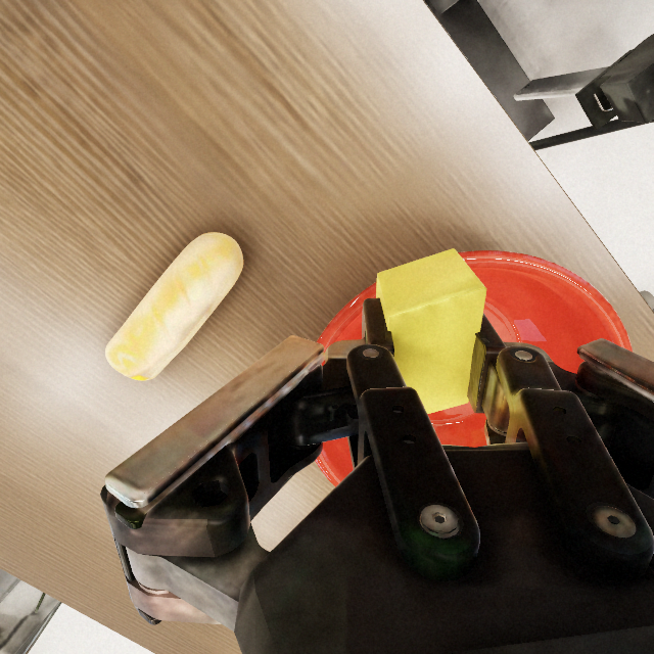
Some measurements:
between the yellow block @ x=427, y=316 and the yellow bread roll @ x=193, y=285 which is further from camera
That's the yellow bread roll.

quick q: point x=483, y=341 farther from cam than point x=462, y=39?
No

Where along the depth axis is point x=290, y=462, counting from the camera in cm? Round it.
About 12 centimetres.

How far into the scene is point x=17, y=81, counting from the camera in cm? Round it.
About 22 centimetres.

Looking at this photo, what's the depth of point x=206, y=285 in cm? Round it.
The camera is 24 centimetres from point x=206, y=285.

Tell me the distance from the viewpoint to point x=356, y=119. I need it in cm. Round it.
23 centimetres.

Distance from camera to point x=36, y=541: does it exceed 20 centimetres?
Yes

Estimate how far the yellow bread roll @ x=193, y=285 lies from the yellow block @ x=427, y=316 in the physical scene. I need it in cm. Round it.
That's roughly 14 centimetres.

